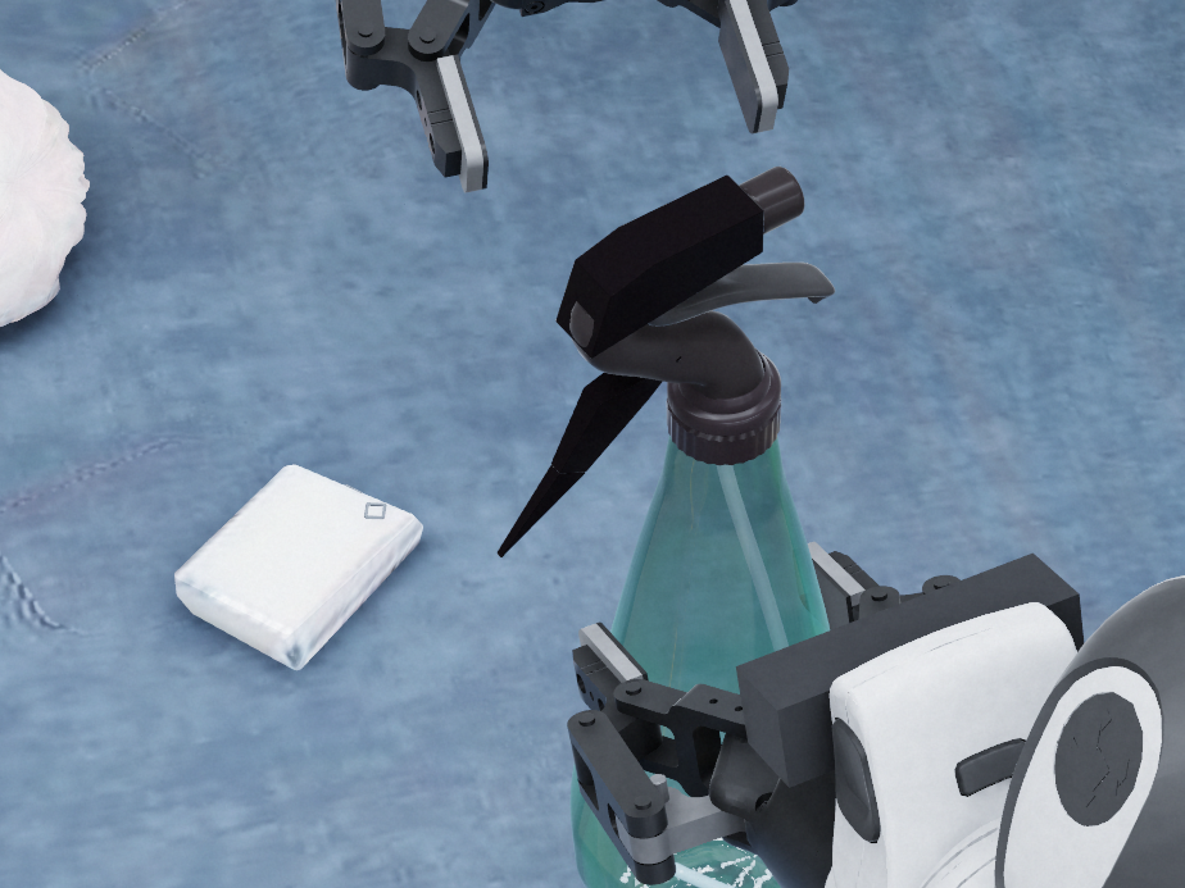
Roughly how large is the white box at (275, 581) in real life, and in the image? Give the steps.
Physical span ≈ 7.3 cm
Edge pixels: (227, 632), (360, 491)
Apparent span = √((360 − 227)² + (632 − 491)²) = 194 px
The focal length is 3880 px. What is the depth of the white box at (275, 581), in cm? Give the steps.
Depth = focal length × physical span / apparent span = 3880 × 7.3 / 194 = 146.0 cm
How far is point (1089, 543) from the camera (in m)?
1.418
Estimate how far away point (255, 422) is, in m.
1.467
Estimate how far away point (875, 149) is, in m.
1.548
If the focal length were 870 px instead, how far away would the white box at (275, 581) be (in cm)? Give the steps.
Depth = focal length × physical span / apparent span = 870 × 7.3 / 194 = 32.7 cm
